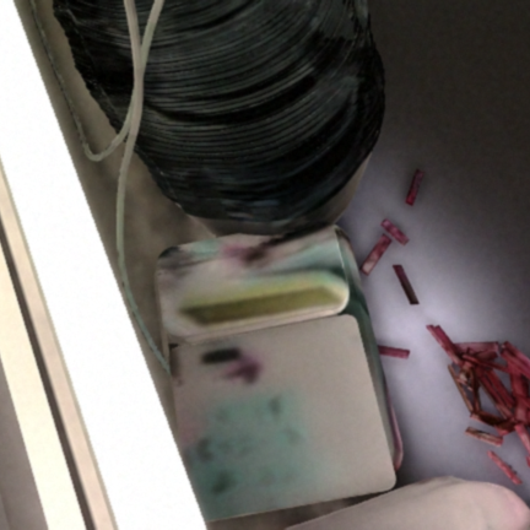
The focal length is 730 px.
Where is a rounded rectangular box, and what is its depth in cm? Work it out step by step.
Position in the image: (307, 335)
Endpoints: (252, 234), (299, 505)
Span in the image = √((299 - 252)² + (505 - 234)²) = 275 px
Actual span ≈ 15.9 cm
Depth = focal length × actual span / span in the image = 730 × 15.9 / 275 = 42.2 cm
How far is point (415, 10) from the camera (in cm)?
52.6
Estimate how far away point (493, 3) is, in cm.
51.9
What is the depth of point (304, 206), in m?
0.425
